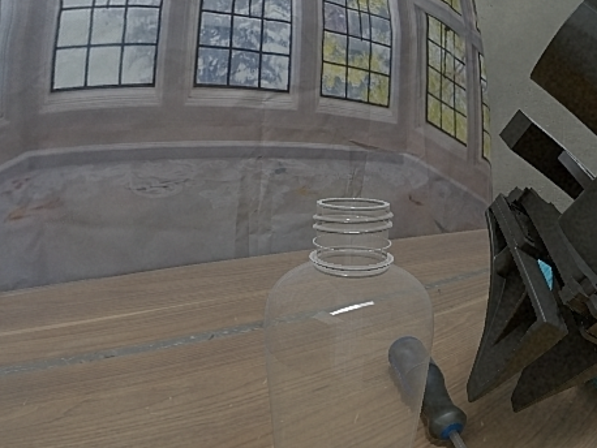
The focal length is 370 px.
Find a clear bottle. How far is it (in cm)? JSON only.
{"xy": [374, 327], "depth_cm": 10.3}
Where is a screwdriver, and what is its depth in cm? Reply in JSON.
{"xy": [443, 414], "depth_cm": 22.2}
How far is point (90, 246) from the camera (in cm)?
51.3
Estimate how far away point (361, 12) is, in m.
0.63
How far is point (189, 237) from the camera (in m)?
0.59
